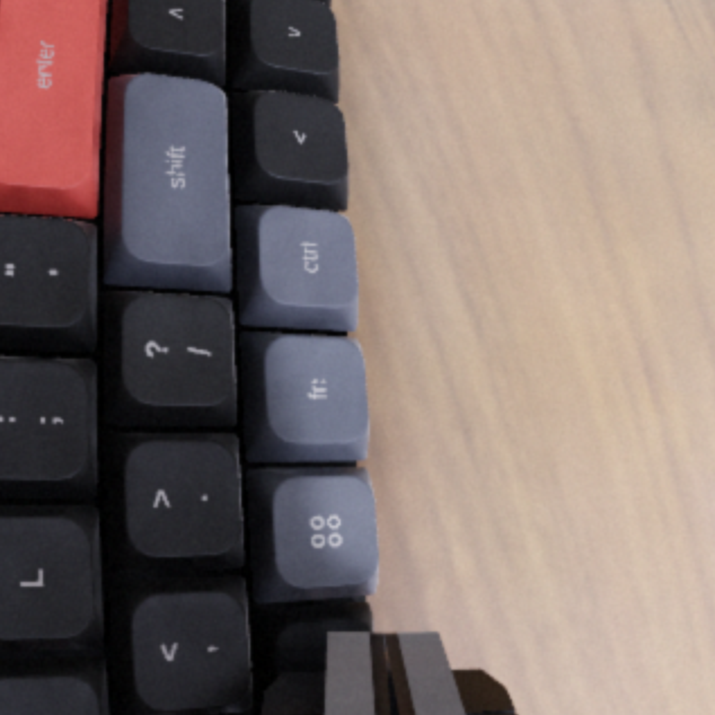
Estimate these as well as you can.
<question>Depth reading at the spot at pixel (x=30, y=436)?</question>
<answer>4.0 inches.</answer>
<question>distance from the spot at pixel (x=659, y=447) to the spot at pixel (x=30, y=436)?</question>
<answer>4.7 inches.</answer>
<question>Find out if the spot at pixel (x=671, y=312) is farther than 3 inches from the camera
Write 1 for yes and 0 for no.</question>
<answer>1</answer>
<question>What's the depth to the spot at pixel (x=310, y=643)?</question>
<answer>4.5 inches.</answer>
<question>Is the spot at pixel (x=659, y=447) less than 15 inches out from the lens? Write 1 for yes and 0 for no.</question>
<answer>1</answer>
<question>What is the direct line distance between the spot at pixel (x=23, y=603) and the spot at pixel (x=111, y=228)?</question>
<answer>2.0 inches.</answer>
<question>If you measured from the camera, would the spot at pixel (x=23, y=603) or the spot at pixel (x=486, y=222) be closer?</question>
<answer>The spot at pixel (x=23, y=603).</answer>
